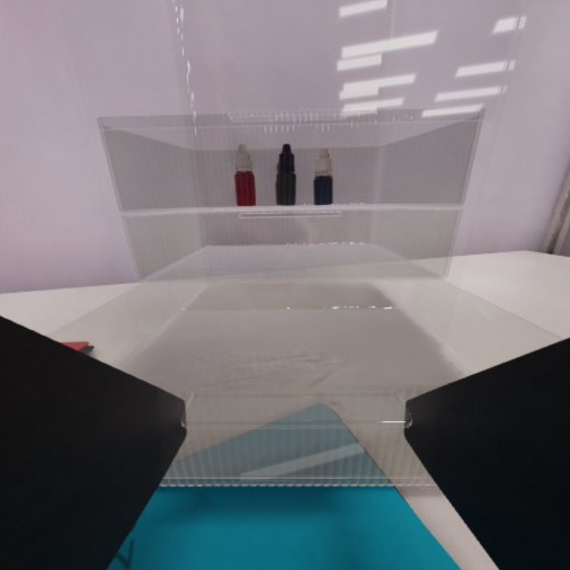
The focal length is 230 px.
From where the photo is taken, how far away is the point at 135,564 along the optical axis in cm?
7.3

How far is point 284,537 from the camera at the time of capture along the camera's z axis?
0.079 meters

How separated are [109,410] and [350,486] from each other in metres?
0.098

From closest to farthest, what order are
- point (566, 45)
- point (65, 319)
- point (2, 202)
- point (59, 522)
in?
point (59, 522) → point (65, 319) → point (2, 202) → point (566, 45)

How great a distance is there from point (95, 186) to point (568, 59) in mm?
860

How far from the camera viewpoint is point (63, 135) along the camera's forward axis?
31.5 centimetres

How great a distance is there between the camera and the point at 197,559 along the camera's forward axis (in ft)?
0.243

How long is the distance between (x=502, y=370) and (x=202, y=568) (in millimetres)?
103

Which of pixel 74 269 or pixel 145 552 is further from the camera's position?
pixel 74 269

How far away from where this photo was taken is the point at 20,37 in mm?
279

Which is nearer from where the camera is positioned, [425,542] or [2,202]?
[425,542]

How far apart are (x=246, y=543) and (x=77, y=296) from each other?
0.362 m

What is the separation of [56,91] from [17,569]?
47.1 cm

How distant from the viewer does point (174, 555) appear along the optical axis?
7.5 centimetres

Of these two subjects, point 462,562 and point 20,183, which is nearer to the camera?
point 462,562

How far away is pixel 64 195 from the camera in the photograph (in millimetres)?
335

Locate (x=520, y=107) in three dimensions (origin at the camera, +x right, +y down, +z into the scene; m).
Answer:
(0.452, -0.339, 0.448)

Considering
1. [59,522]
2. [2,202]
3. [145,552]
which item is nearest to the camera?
[59,522]

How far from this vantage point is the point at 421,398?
0.061 meters

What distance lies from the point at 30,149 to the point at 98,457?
1.516ft

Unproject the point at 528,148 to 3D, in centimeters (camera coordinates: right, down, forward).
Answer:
(50.1, -28.0, 48.0)

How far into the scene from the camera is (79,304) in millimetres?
287

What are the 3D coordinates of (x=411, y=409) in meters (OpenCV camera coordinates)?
(0.036, 0.036, 0.066)
